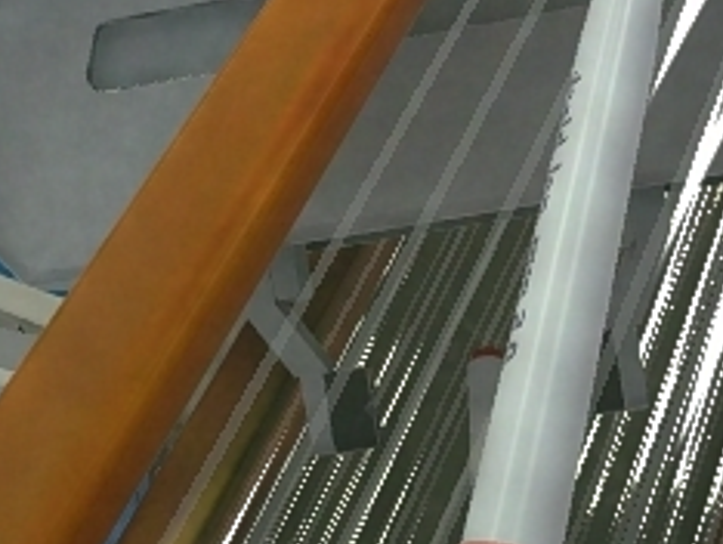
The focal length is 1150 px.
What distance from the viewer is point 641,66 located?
14.5 centimetres

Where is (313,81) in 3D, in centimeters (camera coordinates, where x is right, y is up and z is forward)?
(-0.6, 2.5, 15.3)

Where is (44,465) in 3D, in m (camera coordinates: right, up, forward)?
(-0.035, -0.021, 0.129)

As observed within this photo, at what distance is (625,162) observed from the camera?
13.8 centimetres

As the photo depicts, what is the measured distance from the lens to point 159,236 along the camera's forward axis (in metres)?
0.143

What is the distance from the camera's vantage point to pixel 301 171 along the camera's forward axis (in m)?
0.149

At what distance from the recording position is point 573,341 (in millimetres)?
124

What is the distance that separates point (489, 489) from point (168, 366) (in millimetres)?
41

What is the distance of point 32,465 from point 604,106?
0.259 ft

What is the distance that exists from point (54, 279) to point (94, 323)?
0.392ft

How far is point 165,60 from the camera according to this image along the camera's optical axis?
0.825 feet

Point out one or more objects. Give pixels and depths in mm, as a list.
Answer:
- white pen (625, 32): 146 mm

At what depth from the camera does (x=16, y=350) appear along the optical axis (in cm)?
44.2

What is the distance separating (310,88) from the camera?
0.501 feet
